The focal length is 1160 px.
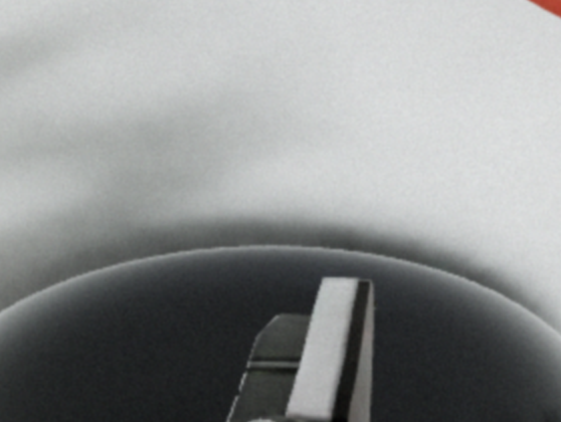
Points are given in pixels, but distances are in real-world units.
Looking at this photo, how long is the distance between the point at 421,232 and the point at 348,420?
0.699 feet

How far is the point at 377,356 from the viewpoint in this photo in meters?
0.295

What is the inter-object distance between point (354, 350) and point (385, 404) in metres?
0.157

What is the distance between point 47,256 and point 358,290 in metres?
0.208

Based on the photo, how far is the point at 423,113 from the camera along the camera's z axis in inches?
11.50

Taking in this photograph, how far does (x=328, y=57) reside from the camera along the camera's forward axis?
0.277m

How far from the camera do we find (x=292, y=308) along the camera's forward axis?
30.1 cm

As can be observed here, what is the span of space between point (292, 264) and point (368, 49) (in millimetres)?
68

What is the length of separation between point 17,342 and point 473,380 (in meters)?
0.119

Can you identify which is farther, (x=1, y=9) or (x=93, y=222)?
(x=93, y=222)

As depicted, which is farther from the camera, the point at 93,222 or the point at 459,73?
the point at 93,222

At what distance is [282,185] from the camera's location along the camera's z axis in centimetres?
31.6

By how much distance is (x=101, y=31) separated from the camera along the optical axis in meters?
0.271

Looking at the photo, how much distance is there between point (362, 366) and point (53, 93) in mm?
171

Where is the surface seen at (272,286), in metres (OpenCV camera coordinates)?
(-0.002, 0.019, 0.307)

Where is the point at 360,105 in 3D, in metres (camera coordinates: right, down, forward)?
(0.020, -0.026, 0.290)

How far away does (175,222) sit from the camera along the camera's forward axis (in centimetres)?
32.9

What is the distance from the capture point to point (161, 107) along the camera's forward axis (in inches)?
11.48

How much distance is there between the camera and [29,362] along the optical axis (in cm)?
31.0

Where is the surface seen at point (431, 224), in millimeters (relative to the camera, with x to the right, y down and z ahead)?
(43, 4, 329)
